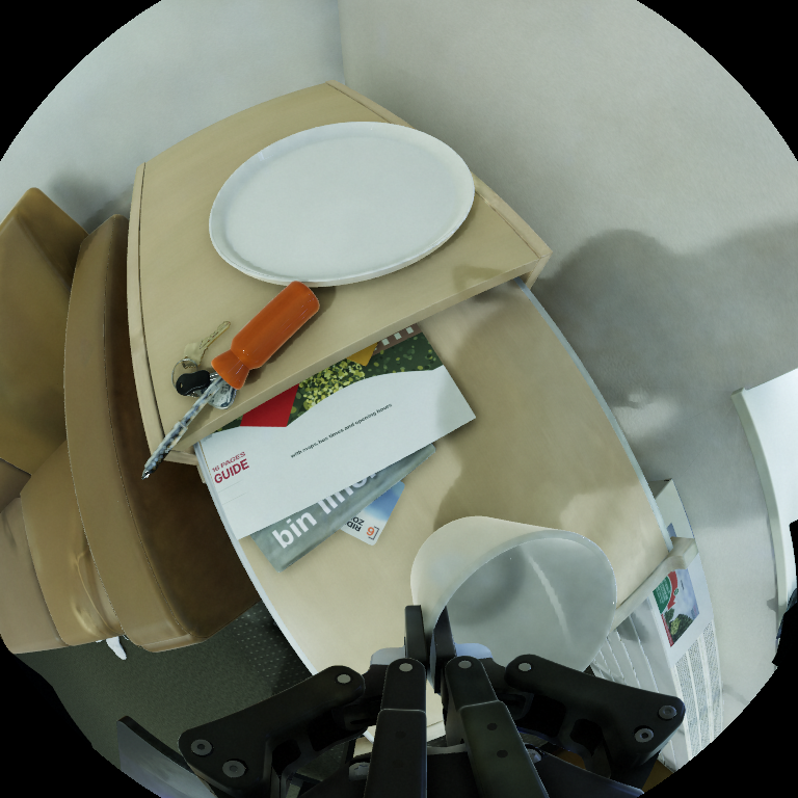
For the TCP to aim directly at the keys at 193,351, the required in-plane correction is 0.180 meters left and 0.144 meters up.
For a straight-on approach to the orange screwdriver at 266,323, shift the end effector 0.101 meters left and 0.155 meters up.
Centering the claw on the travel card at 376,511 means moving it 0.028 meters left and 0.022 meters up.
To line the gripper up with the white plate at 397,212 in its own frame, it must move 0.276 meters up.
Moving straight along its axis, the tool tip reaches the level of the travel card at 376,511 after 0.111 meters.
